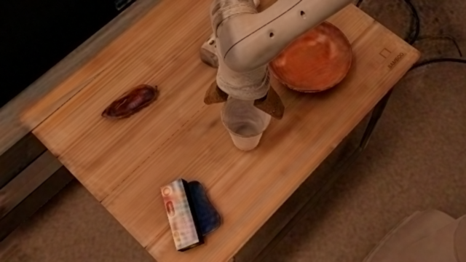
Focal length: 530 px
1. Along whichever side is longest, how long is the dark vegetable in feet? Just the number.
0.5
2. What's the distance from my viewpoint to the dark vegetable in feet? Just the number.
4.1
3. Is the dark vegetable's width under 0.064ft? True or false?
False.
